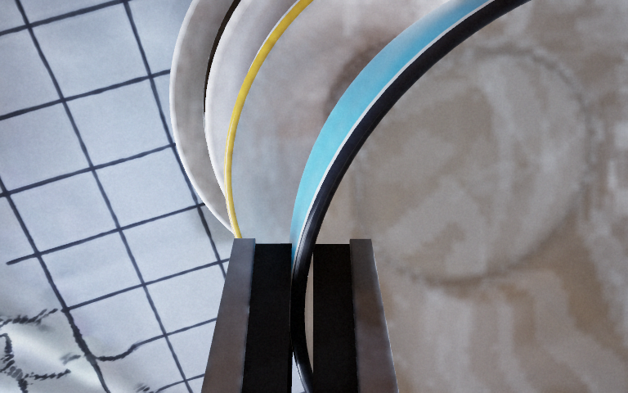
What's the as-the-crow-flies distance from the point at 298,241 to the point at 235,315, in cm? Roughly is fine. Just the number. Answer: 2
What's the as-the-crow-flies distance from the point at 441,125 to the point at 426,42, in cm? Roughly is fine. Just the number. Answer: 8
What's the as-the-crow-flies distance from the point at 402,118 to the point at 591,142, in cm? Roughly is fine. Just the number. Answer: 6
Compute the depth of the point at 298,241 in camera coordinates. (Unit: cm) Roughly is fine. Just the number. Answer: 11
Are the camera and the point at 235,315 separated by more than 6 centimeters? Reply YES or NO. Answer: YES.
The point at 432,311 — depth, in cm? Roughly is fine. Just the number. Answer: 19
